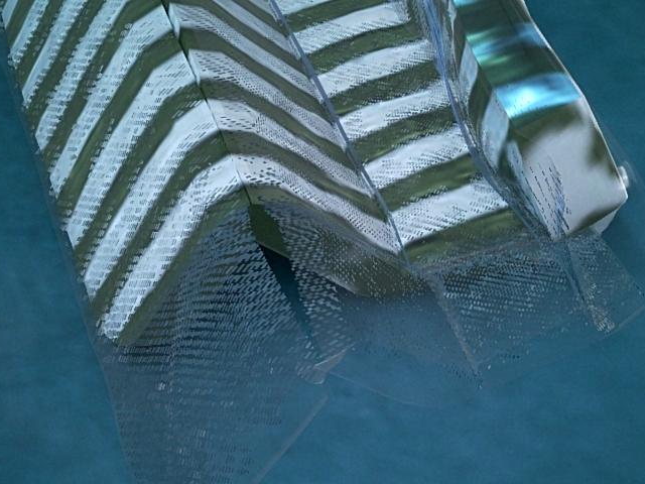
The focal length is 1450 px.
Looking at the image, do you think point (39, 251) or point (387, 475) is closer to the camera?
point (387, 475)

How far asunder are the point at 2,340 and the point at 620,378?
153 mm

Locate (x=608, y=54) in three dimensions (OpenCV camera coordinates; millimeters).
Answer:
(87, -57, 441)

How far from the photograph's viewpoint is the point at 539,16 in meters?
0.454

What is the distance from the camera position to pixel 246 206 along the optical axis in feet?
1.069

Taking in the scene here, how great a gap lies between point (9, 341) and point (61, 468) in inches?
1.68

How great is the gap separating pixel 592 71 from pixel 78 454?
0.197 m

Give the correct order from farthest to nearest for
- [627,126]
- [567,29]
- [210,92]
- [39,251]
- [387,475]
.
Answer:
[567,29] → [627,126] → [39,251] → [210,92] → [387,475]

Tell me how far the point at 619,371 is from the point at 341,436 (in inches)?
2.79

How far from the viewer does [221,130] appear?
345 millimetres

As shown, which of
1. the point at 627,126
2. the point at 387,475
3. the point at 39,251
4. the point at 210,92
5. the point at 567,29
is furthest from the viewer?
the point at 567,29

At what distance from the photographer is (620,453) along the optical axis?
13.25 inches

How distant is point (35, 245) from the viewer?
1.264 ft

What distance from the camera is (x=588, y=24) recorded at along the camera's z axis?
0.451 metres

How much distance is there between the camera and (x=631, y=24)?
1.480 feet

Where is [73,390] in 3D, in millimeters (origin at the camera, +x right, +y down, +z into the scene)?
(-61, 36, 351)

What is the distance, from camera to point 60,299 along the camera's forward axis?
371 mm

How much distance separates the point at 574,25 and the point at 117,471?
0.210 meters

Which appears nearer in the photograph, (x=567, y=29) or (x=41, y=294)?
(x=41, y=294)

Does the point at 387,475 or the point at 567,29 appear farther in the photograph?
the point at 567,29

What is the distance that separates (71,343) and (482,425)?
10.4cm

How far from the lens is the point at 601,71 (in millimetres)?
435

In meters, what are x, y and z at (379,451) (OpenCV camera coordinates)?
(0.013, 0.049, 0.337)
